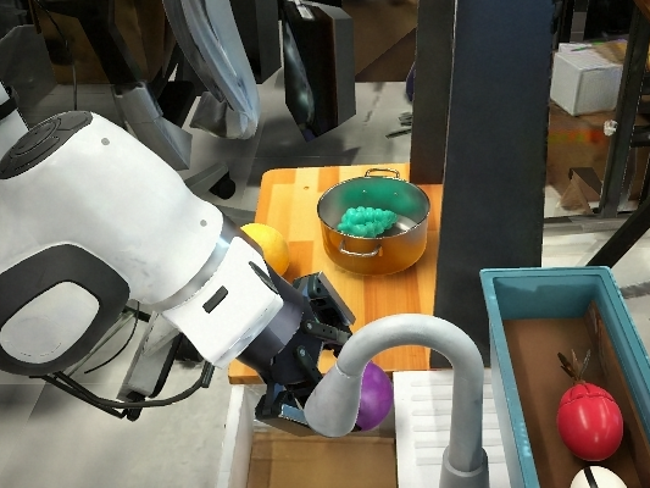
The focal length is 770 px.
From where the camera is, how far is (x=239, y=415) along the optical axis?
0.743 metres

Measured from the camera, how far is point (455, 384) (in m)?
0.523

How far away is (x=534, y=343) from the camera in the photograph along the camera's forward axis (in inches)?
23.44

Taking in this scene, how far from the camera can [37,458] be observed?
1434mm

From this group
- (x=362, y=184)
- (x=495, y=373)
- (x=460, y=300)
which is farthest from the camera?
(x=362, y=184)

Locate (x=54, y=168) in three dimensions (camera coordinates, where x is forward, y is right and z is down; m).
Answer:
(0.477, -0.165, -0.046)

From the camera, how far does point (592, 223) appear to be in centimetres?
175.8

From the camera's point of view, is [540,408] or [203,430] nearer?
[540,408]

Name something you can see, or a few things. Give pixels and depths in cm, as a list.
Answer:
- grey faucet spout (343, 378): 51.6 cm
- red toy vegetable (579, 426): 49.1 cm
- silver pot (364, 260): 85.5 cm

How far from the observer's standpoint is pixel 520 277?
599 millimetres

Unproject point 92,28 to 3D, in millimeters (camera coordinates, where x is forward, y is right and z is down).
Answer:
(1281, -383, -354)

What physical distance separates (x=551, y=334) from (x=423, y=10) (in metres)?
0.449

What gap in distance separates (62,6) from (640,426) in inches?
43.70

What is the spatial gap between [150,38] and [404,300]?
89.5cm

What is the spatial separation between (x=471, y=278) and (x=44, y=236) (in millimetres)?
365

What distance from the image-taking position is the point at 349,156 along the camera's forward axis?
88.68 inches

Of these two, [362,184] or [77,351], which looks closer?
[77,351]

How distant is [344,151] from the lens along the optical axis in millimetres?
2277
